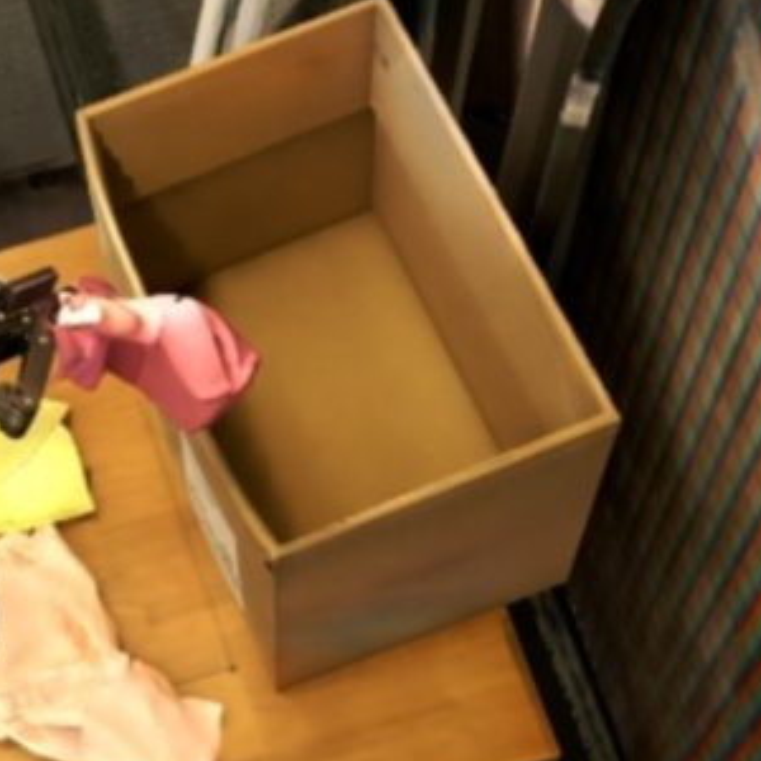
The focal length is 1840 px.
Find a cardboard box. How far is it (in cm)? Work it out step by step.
Position in the image: (239, 194)
Endpoints: (230, 53), (474, 618)
Apparent size = sqrt((474 - 230)^2 + (618 - 53)^2) = 615 px
True size ≈ 48.8 cm
Depth = focal length * true size / apparent size = 1840 * 48.8 / 615 = 146.0 cm
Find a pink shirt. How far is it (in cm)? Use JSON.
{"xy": [158, 353], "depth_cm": 109.5}
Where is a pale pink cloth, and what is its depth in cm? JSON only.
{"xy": [69, 665], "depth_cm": 150.8}
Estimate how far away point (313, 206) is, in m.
1.650
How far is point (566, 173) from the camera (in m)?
1.458
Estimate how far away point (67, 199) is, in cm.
279.9
